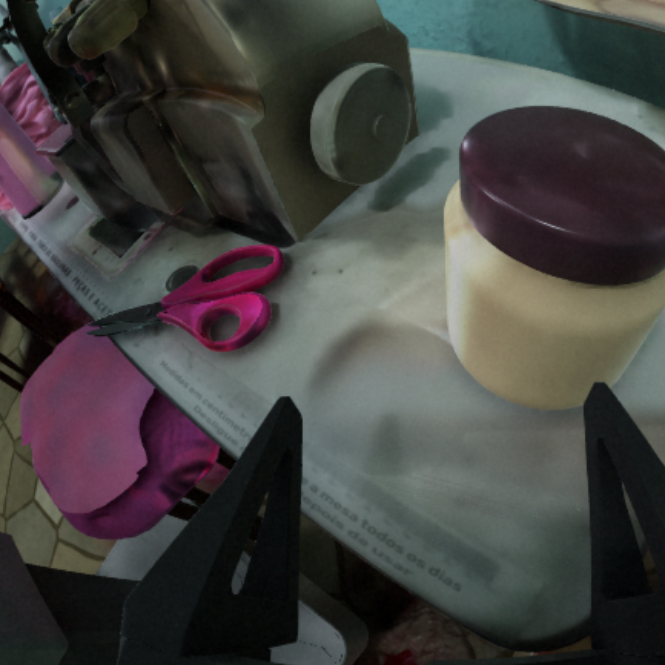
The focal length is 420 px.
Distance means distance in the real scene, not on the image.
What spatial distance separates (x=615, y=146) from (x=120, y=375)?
454 millimetres

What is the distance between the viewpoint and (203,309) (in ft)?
0.793

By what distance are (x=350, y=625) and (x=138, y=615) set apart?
695 millimetres

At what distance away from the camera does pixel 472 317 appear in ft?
0.476

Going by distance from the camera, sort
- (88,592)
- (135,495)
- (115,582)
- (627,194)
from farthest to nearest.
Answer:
(115,582), (88,592), (135,495), (627,194)

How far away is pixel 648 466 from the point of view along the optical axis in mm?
69

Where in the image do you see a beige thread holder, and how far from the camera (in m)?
(628, 5), 0.102 m

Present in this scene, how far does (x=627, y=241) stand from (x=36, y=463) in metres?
0.494

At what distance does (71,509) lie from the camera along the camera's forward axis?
0.326 metres

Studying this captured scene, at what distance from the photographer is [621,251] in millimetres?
89

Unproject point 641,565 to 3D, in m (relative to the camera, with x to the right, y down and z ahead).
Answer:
(0.086, 0.063, 0.081)

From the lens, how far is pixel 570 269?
101 mm

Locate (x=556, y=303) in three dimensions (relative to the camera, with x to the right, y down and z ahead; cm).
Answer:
(6.5, -1.0, 11.0)

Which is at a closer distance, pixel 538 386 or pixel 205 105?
pixel 538 386

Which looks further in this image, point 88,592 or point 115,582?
point 115,582

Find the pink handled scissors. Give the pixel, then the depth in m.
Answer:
[237,297], 0.238 m

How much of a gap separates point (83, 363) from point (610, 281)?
0.496 m

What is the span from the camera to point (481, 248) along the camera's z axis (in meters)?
0.125

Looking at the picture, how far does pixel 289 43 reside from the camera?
0.185m
